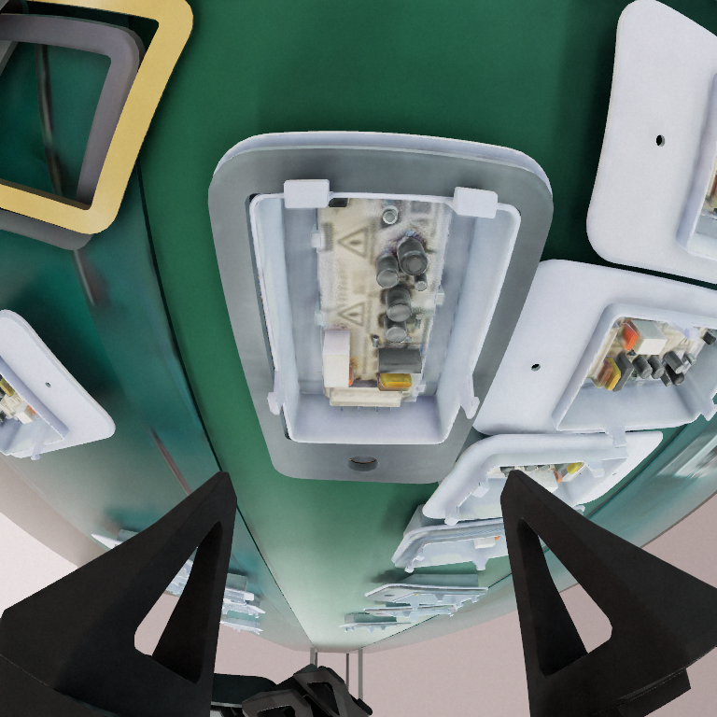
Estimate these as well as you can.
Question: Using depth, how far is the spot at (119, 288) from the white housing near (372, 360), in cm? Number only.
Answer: 12.4

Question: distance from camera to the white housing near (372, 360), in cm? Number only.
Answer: 16.1

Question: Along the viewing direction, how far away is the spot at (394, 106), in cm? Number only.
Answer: 10.1

